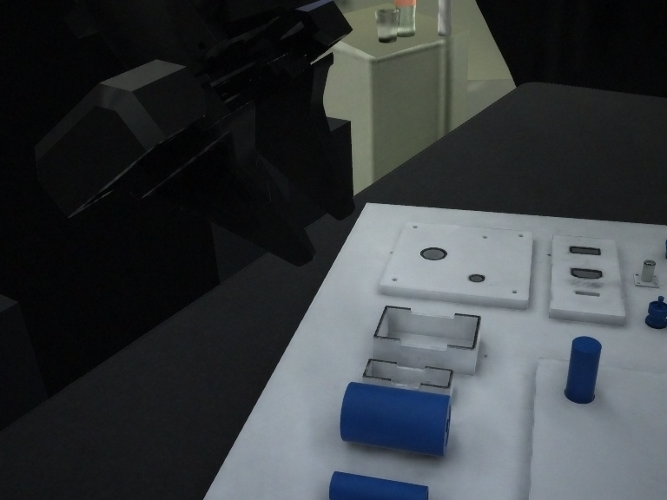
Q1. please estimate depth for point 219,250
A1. about 987 mm

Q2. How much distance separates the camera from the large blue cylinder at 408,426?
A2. about 388 mm

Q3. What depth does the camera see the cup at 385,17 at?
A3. about 2046 mm

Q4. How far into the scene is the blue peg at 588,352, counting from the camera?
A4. about 398 mm

